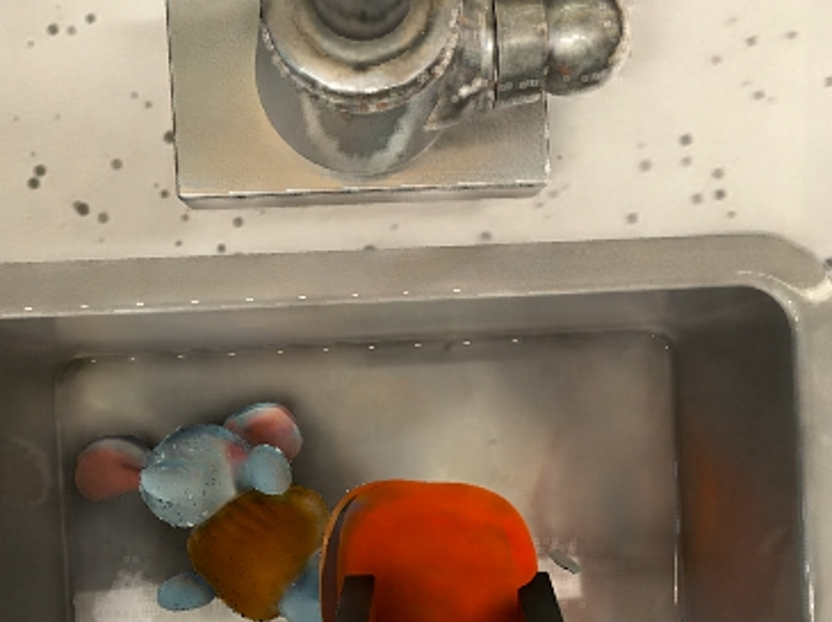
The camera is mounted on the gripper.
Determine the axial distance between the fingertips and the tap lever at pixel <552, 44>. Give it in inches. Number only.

0.9

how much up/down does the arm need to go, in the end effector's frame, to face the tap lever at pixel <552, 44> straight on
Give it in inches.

4.5 up

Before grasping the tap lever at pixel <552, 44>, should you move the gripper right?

yes

